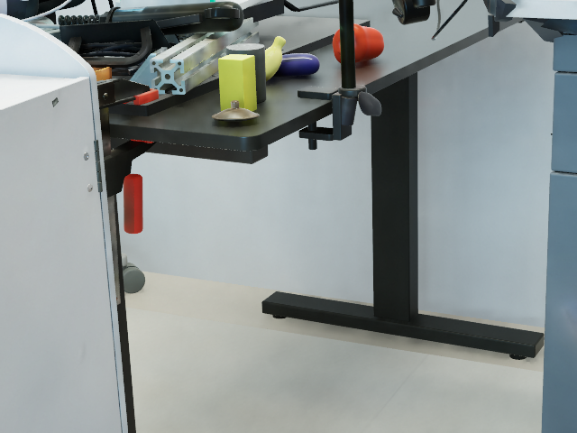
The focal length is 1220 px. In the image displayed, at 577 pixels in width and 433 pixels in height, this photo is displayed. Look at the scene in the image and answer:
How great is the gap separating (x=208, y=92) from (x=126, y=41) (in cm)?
13.1

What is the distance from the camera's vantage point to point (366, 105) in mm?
1374

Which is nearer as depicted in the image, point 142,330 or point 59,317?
point 59,317

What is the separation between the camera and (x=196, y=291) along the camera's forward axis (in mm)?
2770

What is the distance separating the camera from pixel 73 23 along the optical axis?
1599mm

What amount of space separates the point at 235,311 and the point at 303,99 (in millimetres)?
1311

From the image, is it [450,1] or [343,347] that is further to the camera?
[343,347]

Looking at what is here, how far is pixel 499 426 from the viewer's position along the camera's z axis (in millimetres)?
2124

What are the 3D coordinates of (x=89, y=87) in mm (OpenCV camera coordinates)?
(-163, -106, 1005)

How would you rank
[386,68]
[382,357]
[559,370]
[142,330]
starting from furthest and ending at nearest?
[142,330] → [382,357] → [559,370] → [386,68]

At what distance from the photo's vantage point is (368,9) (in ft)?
6.67

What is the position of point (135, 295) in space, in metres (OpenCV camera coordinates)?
(-0.345, 0.178, 2.762)

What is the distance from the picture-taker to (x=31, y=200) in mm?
948

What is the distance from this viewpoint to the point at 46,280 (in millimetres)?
977

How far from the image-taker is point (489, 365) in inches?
92.65

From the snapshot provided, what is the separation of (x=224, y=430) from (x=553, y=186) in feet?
2.67

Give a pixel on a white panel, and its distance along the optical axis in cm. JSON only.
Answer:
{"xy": [17, 52], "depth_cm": 102.8}

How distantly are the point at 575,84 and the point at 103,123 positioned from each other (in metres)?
0.63
